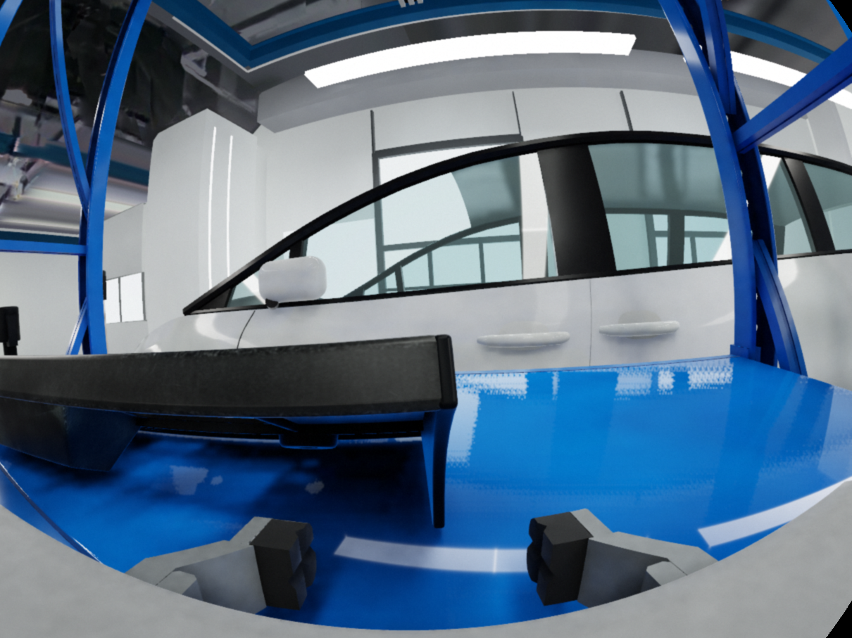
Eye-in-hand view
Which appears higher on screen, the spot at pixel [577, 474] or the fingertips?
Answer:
The spot at pixel [577, 474]
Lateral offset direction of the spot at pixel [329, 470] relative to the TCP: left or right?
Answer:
Left
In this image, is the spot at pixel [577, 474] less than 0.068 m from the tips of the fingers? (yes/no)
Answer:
No
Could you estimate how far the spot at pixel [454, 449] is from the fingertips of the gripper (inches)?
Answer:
~5.0 in
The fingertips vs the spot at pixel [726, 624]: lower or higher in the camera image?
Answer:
Higher
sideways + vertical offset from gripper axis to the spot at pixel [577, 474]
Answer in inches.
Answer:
Right 3.0 in, down 0.5 in
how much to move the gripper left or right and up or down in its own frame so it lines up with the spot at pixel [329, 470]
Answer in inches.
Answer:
Left 1.9 in, down 0.6 in
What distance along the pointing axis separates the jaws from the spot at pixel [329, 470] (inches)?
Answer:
~4.0 in
